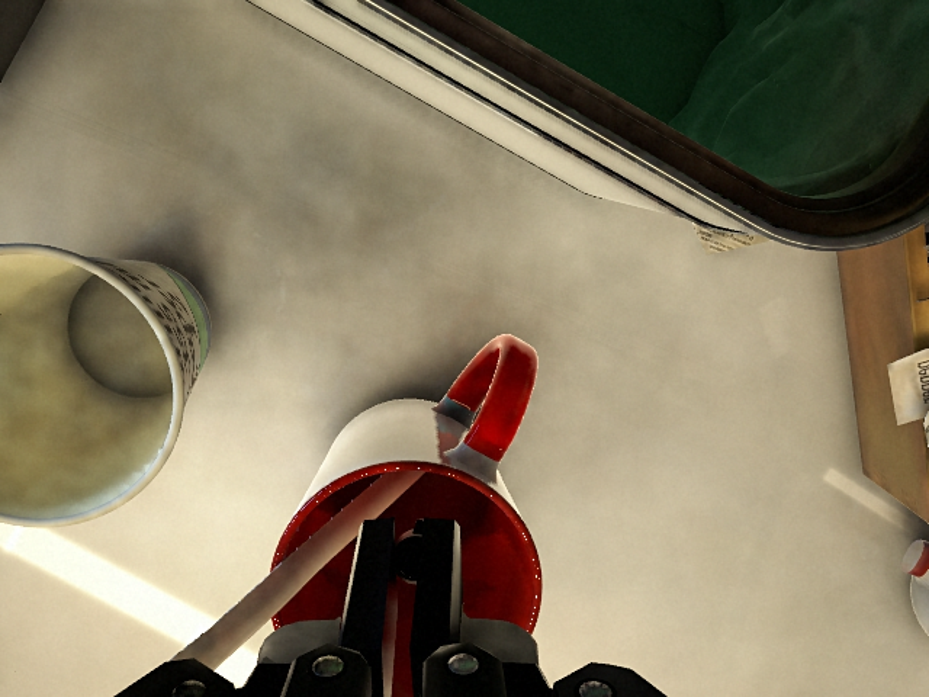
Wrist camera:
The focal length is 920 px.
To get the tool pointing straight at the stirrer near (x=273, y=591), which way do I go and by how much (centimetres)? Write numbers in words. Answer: five centimetres left and seven centimetres down
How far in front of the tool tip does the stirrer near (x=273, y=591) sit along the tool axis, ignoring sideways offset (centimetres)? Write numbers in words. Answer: nine centimetres
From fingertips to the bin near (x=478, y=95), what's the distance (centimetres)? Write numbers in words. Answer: eleven centimetres
